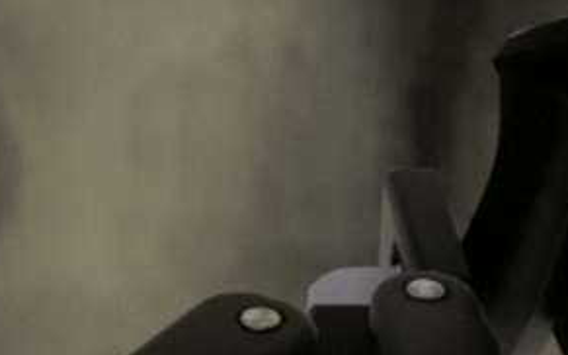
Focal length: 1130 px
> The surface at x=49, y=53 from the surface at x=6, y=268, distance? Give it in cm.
About 7.1 centimetres.
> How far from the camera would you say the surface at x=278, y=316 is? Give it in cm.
About 11.8 centimetres.
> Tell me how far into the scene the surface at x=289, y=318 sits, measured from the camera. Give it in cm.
About 11.8 centimetres.
